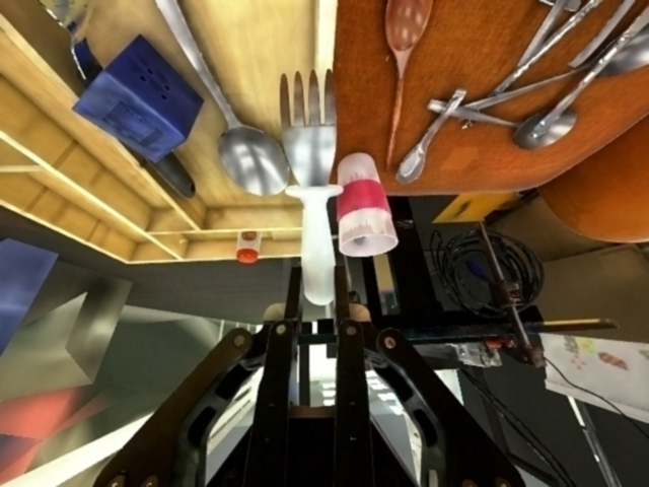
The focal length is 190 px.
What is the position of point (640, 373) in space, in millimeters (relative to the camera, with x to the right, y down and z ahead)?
(1192, 492, 735)

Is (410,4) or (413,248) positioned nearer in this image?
(410,4)

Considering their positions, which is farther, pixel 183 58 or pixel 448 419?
pixel 183 58

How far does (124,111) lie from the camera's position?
0.365ft

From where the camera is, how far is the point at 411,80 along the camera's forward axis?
248mm

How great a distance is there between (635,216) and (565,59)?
36.9 cm

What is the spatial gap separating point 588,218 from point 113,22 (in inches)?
30.08

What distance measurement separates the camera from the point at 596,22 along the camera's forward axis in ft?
0.689

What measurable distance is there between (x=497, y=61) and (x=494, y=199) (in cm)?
134.3

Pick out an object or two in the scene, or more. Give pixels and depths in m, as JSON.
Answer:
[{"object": "white handled fork", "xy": [308, 144], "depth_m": 0.095}, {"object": "wooden spoon", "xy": [411, 28], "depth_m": 0.202}, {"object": "large silver steel spoon", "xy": [237, 157], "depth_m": 0.188}]

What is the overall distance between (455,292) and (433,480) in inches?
15.46

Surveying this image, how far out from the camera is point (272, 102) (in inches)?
6.07

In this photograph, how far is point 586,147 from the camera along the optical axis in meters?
0.353

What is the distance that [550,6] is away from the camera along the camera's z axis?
198mm

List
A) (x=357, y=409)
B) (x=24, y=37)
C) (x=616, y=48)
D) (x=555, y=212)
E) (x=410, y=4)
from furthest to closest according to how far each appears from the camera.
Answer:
(x=555, y=212) → (x=616, y=48) → (x=410, y=4) → (x=24, y=37) → (x=357, y=409)

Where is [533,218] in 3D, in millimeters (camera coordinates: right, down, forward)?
(1204, -143, 1120)

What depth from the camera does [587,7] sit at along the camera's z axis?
0.195 metres

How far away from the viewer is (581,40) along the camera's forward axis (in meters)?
0.222
